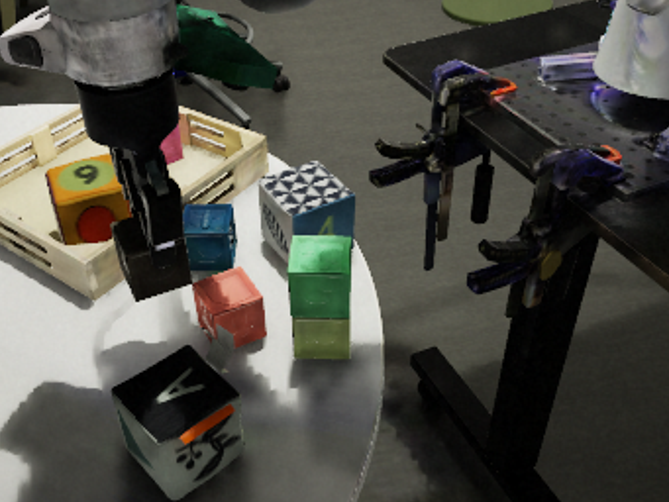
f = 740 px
From the viewpoint of this photo, the dark cube at <136, 273> is 62.5 cm away.
Measured from the camera, the closer of the surface at <308, 324> and the surface at <279, 257> is the surface at <308, 324>.
From the viewpoint of this photo, the surface at <381, 120> is 254.8 cm away.
Measured from the camera, the lime green cube at <324, 344> is 69.9 cm away.
The surface at <501, 220> is at a depth of 211.0 cm.
